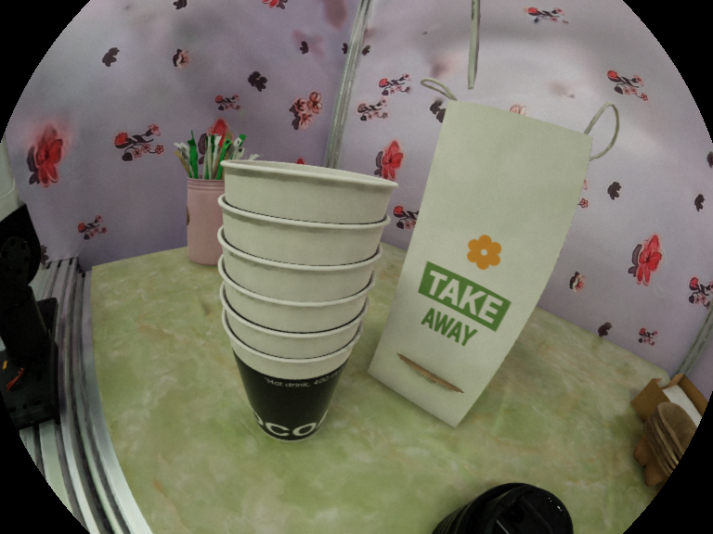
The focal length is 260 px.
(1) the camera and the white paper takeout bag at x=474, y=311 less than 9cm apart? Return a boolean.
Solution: False
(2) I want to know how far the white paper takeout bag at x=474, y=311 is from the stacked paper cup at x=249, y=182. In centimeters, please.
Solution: 17.2
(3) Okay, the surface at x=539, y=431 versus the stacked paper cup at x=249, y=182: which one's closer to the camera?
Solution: stacked paper cup at x=249, y=182
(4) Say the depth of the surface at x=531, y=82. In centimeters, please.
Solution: 40.3
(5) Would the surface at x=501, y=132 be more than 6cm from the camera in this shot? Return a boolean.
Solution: True
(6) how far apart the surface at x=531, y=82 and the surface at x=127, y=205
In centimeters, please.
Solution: 94.1
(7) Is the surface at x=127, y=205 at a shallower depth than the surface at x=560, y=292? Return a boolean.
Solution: True
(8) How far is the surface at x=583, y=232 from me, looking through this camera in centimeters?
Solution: 41.6
